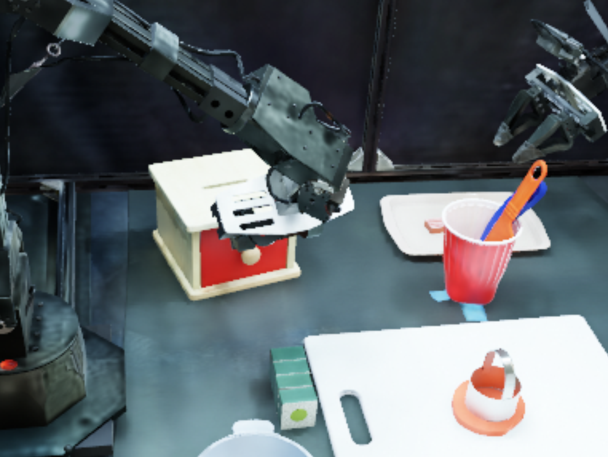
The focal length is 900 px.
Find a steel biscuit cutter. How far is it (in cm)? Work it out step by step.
Pixel: (490, 411)
Opposite edges: (484, 420), (505, 351)
Size in pixels = sqrt((505 - 484)^2 + (420 - 351)^2) = 72 px
True size: about 8.0 cm
Depth = focal length * true size / size in pixels = 900 * 8.0 / 72 = 100.0 cm
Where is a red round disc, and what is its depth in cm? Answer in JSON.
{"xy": [481, 427], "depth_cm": 96.2}
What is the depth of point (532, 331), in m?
1.114
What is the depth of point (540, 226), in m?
1.297
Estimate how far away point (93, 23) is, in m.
0.682
